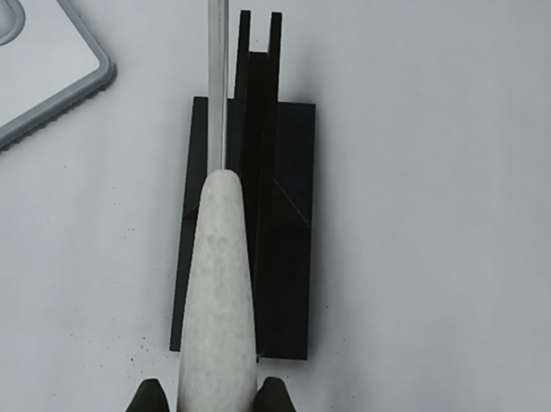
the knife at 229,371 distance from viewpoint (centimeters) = 14.0
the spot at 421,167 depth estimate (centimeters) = 41.3
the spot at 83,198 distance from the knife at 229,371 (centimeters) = 28.0
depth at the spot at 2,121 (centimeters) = 39.1
